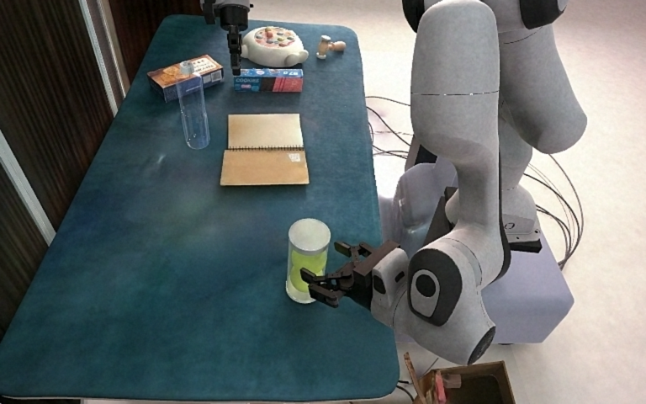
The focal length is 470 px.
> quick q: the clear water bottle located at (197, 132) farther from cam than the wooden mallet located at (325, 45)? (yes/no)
No.
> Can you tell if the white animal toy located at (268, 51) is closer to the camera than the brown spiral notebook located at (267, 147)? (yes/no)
No.
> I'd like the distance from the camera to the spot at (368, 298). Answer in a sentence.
Its depth is about 76 centimeters.
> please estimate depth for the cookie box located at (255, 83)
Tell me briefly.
Depth: 142 centimeters.
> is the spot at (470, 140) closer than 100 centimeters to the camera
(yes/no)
Yes.
